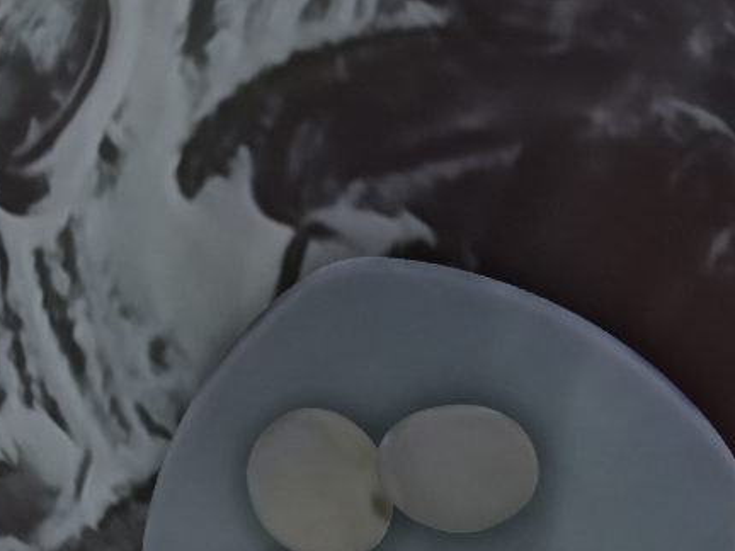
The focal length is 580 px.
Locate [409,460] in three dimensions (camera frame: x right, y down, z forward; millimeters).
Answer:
(11, 55, 165)

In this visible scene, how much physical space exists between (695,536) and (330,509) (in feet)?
0.379

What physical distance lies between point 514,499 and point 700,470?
0.193ft

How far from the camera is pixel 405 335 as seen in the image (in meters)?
0.174

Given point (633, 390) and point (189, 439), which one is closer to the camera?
point (633, 390)

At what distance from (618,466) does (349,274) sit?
4.02 inches

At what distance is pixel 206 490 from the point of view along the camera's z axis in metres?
0.179

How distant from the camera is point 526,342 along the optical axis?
0.166 metres

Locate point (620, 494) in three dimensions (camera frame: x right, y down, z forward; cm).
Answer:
(7.7, 6.9, 16.0)

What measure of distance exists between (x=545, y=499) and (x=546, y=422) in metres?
0.025

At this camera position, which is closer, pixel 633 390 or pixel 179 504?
pixel 633 390

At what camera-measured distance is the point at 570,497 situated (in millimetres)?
164

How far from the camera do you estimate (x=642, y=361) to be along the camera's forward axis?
154 millimetres

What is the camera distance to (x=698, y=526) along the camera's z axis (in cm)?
14.7

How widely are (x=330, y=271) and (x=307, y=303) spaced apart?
12 millimetres

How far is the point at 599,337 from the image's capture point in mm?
158

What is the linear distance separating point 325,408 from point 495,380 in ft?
0.178

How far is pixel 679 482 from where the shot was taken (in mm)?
152

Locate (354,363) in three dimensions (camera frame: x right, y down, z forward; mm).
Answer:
(-4, 27, 178)

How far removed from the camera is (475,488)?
160mm
